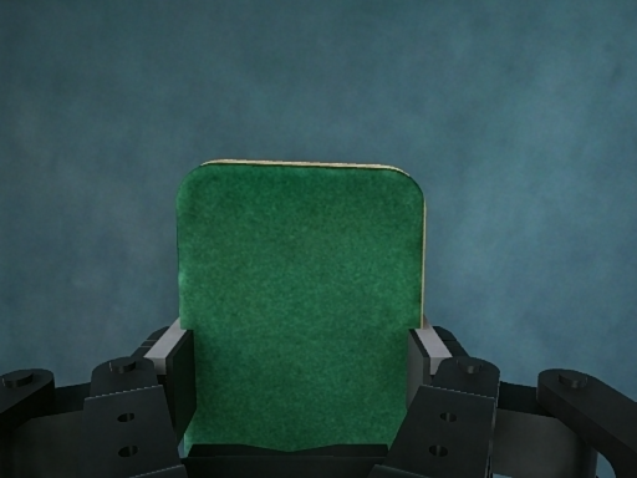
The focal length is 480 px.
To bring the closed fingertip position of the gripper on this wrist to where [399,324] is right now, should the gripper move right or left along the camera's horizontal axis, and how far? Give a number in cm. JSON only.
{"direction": "right", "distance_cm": 2.6}

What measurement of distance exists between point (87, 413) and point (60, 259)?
0.474 ft

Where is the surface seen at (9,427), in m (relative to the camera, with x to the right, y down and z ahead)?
(-0.054, 0.033, 0.083)

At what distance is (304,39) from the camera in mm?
173

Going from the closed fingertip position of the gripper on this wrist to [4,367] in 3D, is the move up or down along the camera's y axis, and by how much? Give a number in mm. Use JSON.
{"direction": "down", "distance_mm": 25}

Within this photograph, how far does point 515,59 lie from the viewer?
170 millimetres

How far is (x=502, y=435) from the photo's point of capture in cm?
9.3

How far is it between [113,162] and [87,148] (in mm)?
11

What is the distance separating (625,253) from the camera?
0.183 metres

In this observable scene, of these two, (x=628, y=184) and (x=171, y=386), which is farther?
(x=628, y=184)

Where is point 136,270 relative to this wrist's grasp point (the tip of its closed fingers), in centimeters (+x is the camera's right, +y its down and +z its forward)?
(-7.0, -1.9, 5.4)

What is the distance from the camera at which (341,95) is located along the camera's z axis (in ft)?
0.578

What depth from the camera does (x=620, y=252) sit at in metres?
0.183

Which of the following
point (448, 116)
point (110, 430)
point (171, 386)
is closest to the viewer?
point (110, 430)

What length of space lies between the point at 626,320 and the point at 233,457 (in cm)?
17.8

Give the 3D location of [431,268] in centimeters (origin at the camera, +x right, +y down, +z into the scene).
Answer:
(4.4, 1.2, 18.8)

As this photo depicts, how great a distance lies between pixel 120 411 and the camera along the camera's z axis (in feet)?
0.238

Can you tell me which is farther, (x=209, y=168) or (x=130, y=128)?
(x=130, y=128)

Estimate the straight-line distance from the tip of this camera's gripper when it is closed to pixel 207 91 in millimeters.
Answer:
101

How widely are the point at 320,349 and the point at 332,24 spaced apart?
11.5 cm

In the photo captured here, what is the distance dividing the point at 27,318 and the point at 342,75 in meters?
0.164

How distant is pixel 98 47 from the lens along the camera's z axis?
0.582 ft

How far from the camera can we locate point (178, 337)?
0.118 m

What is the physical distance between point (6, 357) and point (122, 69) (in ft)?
0.440

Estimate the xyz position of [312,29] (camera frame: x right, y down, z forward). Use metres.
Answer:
(-0.002, -0.075, 0.172)

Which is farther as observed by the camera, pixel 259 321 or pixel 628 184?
pixel 628 184

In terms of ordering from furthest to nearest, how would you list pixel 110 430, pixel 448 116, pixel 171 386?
pixel 448 116 > pixel 171 386 > pixel 110 430
